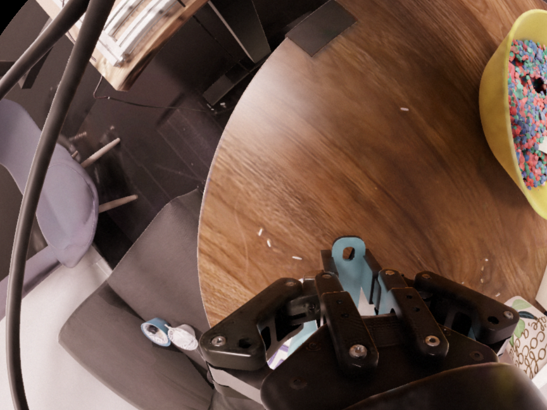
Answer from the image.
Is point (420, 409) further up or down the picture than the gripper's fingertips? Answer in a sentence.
In the picture, point (420, 409) appears further down.
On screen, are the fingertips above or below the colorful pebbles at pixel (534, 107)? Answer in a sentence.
The fingertips appear below the colorful pebbles at pixel (534, 107) in the shot.
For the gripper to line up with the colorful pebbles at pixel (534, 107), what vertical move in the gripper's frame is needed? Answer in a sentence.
From the hand camera's perspective, the colorful pebbles at pixel (534, 107) are offset from the gripper centerline by 13.7 centimetres up.
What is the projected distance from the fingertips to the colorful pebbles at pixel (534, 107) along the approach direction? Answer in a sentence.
Ignoring sideways offset, the colorful pebbles at pixel (534, 107) are ahead of the fingertips along the approach axis by 0.5 centimetres.
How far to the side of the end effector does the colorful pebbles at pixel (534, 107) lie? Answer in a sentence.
The arm's lateral step to align the jaws with the colorful pebbles at pixel (534, 107) is 17.3 centimetres to the right.
